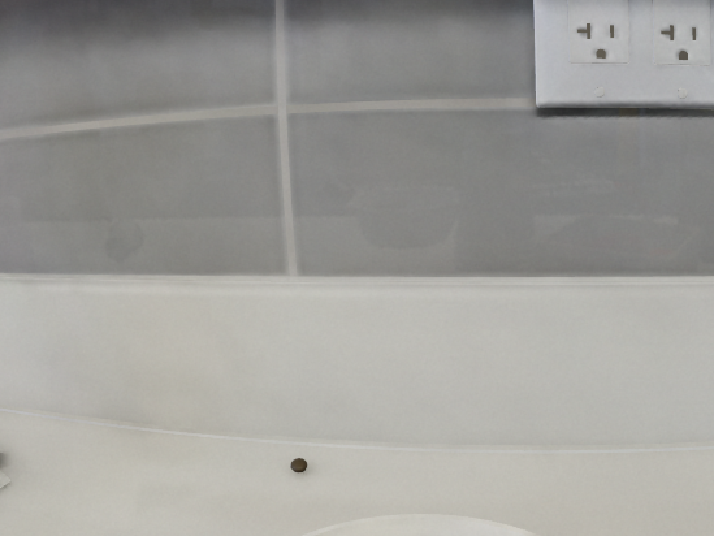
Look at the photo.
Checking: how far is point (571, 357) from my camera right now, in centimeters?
~37.6 cm

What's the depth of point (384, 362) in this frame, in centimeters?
~40.2 cm

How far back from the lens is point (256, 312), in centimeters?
~41.0 cm

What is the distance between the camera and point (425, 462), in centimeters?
~39.2 cm

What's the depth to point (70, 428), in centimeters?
~45.1 cm

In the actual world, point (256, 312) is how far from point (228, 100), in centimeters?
~12.8 cm

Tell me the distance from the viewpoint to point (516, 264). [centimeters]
~37.8 cm

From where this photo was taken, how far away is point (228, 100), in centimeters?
~38.5 cm

